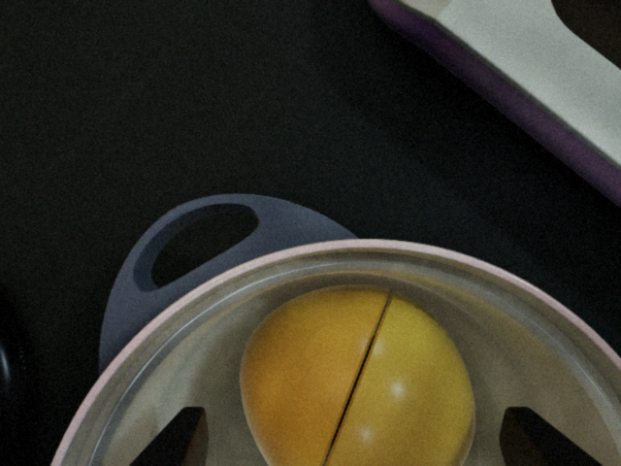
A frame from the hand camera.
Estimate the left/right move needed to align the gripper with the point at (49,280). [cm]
Left: 9.0 centimeters.
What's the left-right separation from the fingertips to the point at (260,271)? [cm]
Left: 1.9 centimeters.
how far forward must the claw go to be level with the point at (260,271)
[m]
0.009 meters.
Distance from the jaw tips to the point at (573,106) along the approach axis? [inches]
1.8 inches.
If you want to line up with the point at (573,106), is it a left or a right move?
Right.
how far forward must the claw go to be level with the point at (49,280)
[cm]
5.2 centimeters.
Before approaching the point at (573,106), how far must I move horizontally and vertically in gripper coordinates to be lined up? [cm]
Right: 5.6 centimeters; up: 5.8 centimeters.
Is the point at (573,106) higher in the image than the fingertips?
Yes.
